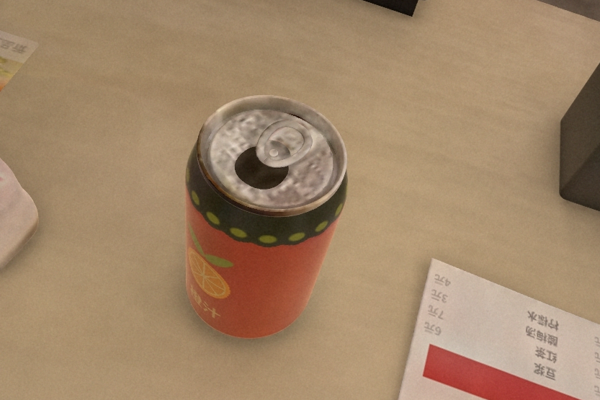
**Grasp planning: width of the can @ [276, 223]? Tell me briefly.**
The can @ [276, 223]: about 6.1 cm.

**Looking at this photo, what's the depth of the can @ [276, 223]? Answer in a sentence.**
Its depth is about 21.1 cm.

